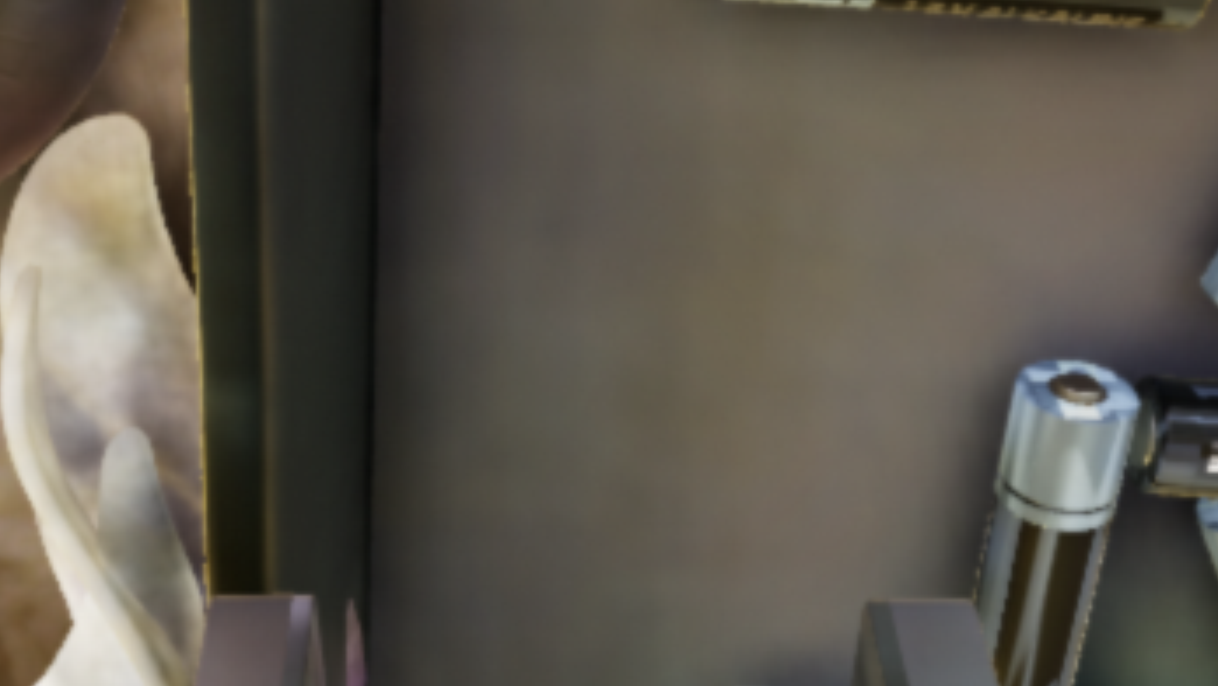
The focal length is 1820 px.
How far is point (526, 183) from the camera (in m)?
0.211
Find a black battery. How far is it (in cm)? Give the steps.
Pixel: (1055, 470)
Opposite edges: (983, 537), (1098, 564)
Span in the image = √((1098 − 983)² + (564 − 537)²) = 118 px
Real span ≈ 1.4 cm
Distance from the camera = focal length × real span ÷ span in the image = 1820 × 1.4 ÷ 118 = 21.6 cm
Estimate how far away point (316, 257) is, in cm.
18.8
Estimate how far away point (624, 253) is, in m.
0.215
